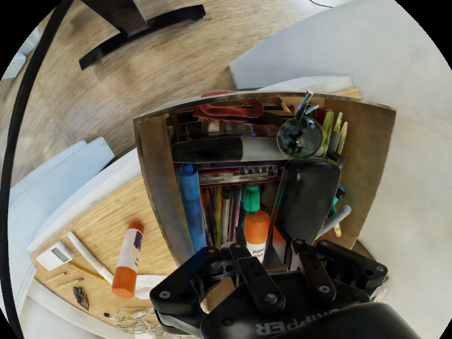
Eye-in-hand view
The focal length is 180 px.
1. Across and up/down, how far is the tangled cables located at (129, 327) from where the TCP is pointing? A rough figure will do.
Left: 29 centimeters; down: 34 centimeters.
2. How far left or right should I steer the arm to line up with pixel (397, 295)? A rough figure will do.
Right: 39 centimeters.
3. With respect to the gripper, is pixel (286, 42) located on the left or on the right?
Right.
4. Is pixel (268, 219) leftwards compared to the claw? Write 1 for yes and 0 for no.
0
5. How far does the hand need to go straight ahead to be even with the tangled cables located at (129, 327)? A rough figure will do.
9 centimeters.
